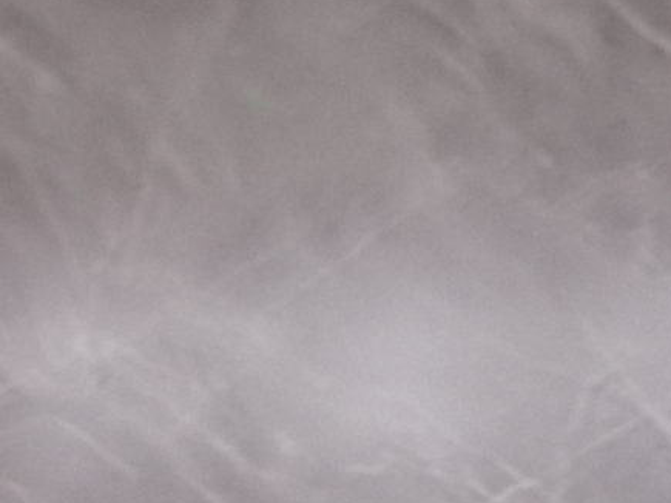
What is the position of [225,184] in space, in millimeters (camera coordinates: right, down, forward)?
(-14, -9, 180)

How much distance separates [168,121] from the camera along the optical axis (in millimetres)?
175

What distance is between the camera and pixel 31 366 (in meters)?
0.189

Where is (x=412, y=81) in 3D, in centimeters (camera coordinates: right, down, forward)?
(1.0, -2.2, 17.6)

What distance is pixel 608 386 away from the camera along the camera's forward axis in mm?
201

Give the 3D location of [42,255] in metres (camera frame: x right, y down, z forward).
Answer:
(-0.038, 0.000, 0.182)

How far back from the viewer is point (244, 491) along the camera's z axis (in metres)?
0.202

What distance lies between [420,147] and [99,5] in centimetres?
4.4

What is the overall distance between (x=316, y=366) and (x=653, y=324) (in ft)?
0.158

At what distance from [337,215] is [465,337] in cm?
2.7

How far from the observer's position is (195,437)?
0.646ft

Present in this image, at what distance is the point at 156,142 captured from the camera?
176mm

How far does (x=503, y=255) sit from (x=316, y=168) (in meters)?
0.029

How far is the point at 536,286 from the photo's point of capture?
19.2cm

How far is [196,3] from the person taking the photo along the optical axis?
0.169 metres

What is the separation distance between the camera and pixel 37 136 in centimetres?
17.4
